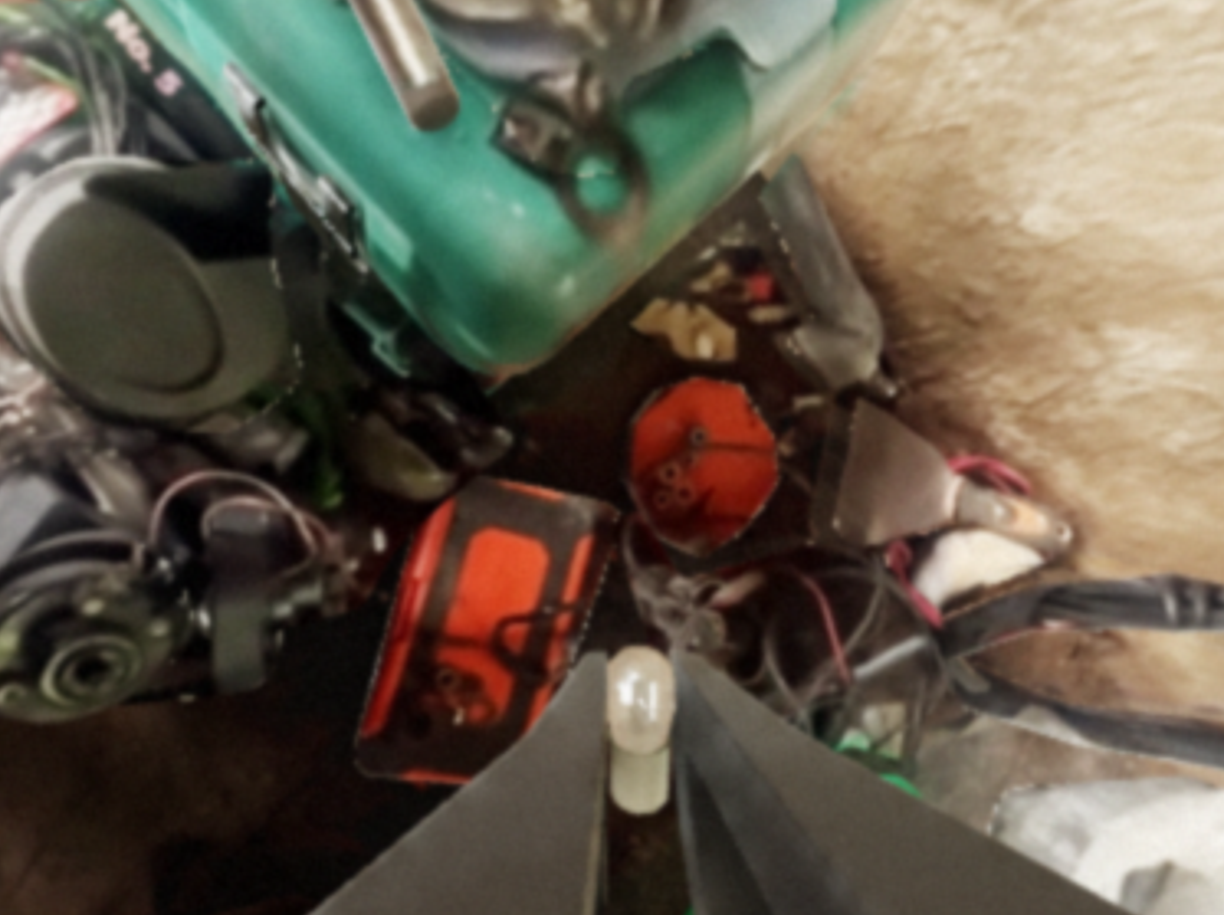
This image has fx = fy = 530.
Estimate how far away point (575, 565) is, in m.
0.272
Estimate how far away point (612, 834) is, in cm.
32.4
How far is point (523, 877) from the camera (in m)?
0.030
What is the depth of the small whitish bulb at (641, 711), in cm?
8.3
